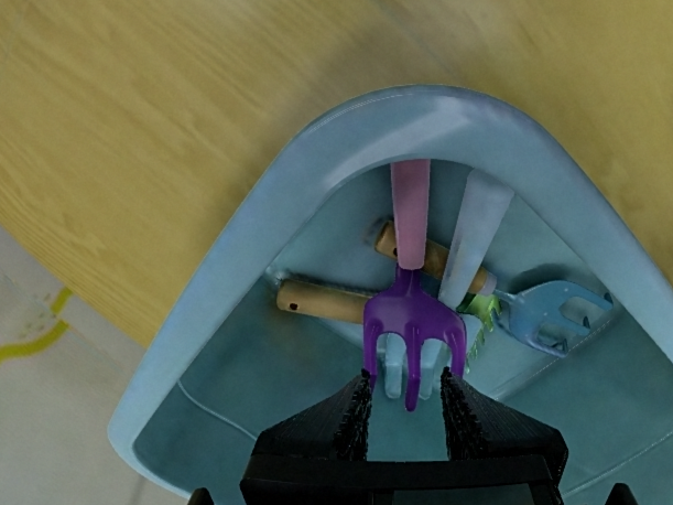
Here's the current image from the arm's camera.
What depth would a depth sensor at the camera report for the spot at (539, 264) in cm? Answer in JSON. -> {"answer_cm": 28.2}
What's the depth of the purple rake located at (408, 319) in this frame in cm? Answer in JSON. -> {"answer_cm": 27.7}
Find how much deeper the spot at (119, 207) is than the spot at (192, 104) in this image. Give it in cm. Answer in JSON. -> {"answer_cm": 5.2}
